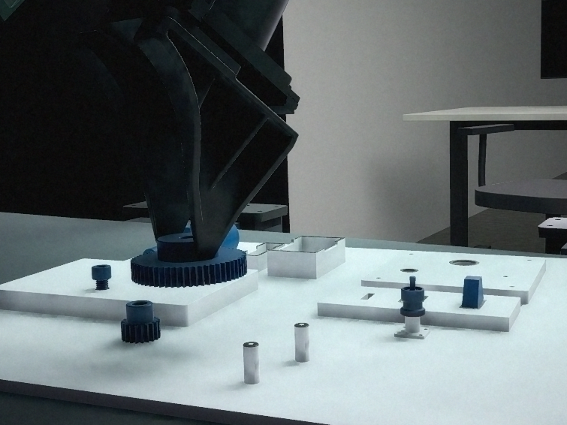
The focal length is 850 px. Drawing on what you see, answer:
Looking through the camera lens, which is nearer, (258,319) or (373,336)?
(373,336)

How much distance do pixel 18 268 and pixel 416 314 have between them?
0.395 meters

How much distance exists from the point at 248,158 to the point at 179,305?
11.1 cm

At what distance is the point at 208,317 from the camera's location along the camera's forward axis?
53.0 cm

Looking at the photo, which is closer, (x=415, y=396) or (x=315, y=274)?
(x=415, y=396)

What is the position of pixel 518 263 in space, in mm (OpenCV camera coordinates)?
(172, 38, 622)

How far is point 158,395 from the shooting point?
395 mm

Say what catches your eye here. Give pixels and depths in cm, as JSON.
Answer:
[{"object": "large blue gear", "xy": [166, 271], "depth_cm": 42.9}, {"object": "small blue gear", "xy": [137, 319], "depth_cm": 47.9}, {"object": "blue upright block", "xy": [474, 293], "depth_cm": 50.3}, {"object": "dark blue flanged cylinder", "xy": [412, 304], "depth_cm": 47.5}]

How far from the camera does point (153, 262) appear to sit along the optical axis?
446 mm

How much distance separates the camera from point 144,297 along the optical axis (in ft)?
1.733

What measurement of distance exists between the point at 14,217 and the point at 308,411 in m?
0.773

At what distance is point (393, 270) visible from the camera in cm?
61.0

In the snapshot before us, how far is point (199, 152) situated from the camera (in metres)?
0.422

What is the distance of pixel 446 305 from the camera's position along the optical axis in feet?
1.678

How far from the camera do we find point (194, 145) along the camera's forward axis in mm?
419

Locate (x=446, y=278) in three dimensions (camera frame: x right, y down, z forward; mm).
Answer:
(111, 45, 580)

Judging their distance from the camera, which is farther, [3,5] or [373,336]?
[3,5]

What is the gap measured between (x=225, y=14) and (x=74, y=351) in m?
0.199
